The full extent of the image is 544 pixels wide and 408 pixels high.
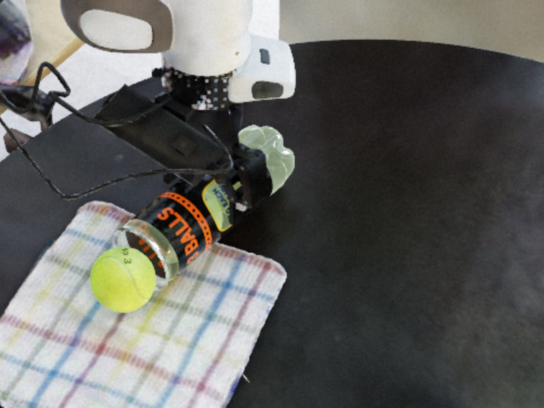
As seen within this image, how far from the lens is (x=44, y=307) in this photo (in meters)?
1.95

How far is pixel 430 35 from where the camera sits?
2.75 m

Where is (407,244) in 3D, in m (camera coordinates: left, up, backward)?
(-0.144, -0.043, -2.017)

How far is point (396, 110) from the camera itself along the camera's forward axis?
7.062 feet

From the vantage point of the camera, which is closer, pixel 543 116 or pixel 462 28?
pixel 543 116

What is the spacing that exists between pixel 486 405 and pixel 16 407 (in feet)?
1.52

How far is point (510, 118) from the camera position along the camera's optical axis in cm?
214.4

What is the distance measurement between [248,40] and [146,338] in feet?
1.07

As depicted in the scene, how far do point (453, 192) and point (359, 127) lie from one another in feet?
0.46

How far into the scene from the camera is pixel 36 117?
216.3 centimetres

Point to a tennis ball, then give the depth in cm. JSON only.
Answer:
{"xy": [120, 283], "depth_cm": 190.1}

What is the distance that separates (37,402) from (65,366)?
51 mm

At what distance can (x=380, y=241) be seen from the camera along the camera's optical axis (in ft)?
6.62

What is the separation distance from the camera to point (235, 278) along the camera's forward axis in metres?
1.98

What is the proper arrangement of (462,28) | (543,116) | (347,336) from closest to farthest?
(347,336), (543,116), (462,28)

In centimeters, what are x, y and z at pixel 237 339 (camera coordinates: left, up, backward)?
(3.5, -13.8, -192.4)

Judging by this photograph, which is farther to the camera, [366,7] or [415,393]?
[366,7]

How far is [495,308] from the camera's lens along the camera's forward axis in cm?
195.7
